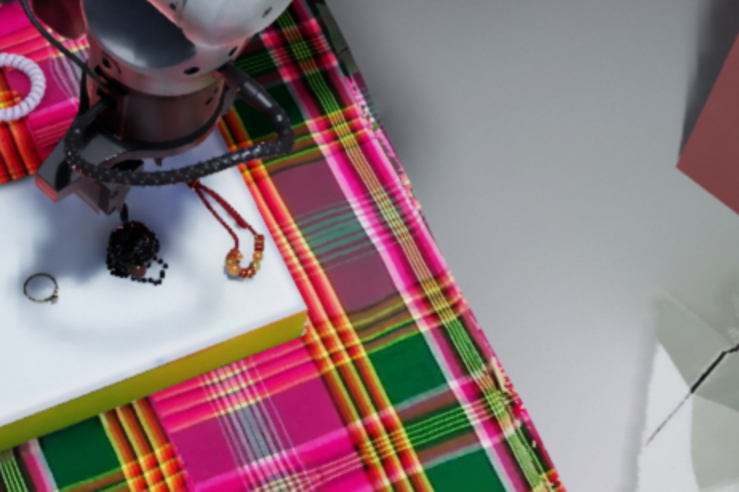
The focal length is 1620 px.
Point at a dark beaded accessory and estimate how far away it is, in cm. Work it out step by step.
Location: (133, 237)
Opposite edges: (131, 280), (145, 223)
Span in the image = sqrt((145 - 131)**2 + (280 - 223)**2) = 59 px
True span ~ 3.5 cm
Distance from the camera = focal length * true span / span in the image = 1620 * 3.5 / 59 = 96.1 cm
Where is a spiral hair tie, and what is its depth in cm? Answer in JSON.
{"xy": [26, 104], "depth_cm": 105.2}
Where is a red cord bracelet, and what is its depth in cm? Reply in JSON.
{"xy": [235, 253], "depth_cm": 97.0}
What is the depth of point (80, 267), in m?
0.97
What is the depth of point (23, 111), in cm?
105.1
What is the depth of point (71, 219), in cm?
98.4
